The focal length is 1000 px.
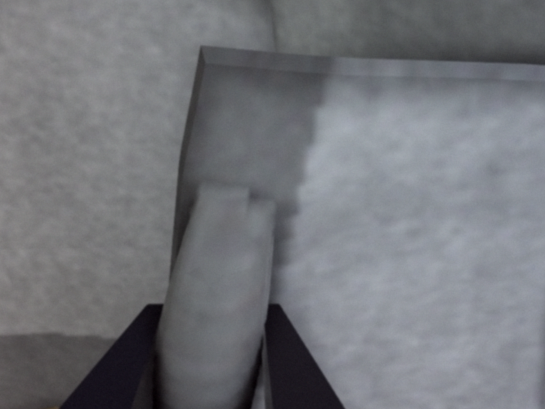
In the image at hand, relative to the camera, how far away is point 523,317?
147 mm

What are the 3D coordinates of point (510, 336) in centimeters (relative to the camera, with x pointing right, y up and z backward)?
(3.5, -2.0, -14.9)

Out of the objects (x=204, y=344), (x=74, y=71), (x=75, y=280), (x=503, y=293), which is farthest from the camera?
(x=75, y=280)

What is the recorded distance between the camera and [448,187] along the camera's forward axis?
0.134 metres

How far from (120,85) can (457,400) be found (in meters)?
0.085

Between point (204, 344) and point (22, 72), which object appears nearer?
point (204, 344)

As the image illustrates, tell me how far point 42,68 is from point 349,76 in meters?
0.085

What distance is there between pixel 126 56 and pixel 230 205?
0.069 metres

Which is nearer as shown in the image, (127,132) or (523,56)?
(523,56)

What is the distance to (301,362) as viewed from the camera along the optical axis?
0.123 m

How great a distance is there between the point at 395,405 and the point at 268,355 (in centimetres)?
4.0

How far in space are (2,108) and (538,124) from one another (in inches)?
4.36

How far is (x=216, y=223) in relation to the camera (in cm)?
12.5

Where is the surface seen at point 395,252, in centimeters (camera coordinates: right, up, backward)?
(1.7, -0.7, -13.9)

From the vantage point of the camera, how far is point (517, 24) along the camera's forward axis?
13.9cm

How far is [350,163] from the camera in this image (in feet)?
0.423

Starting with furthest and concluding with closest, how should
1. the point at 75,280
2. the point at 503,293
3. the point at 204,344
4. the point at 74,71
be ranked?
the point at 75,280, the point at 74,71, the point at 503,293, the point at 204,344

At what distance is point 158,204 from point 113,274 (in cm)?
2.3

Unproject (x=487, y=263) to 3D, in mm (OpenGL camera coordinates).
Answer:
(30, -8, -142)

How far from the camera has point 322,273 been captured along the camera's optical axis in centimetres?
13.8

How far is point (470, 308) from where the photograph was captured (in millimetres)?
146

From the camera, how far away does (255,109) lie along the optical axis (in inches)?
4.96

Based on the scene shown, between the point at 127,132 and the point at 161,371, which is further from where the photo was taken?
the point at 127,132
